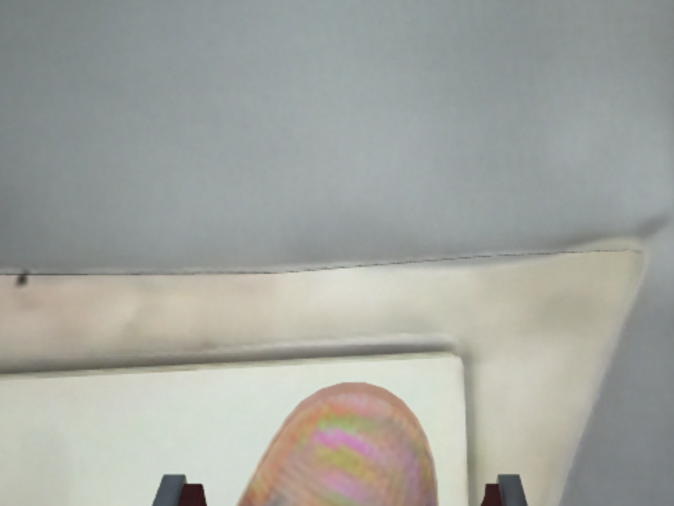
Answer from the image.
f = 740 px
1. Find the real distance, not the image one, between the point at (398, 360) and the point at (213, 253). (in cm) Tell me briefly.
Roughly 7.3 cm in a straight line.
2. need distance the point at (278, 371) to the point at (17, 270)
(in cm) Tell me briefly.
approx 9.7 cm
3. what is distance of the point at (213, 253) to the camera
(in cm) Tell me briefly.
Somewhere near 25.8 cm.
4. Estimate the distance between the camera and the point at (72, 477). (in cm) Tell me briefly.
25.6 cm from the camera.
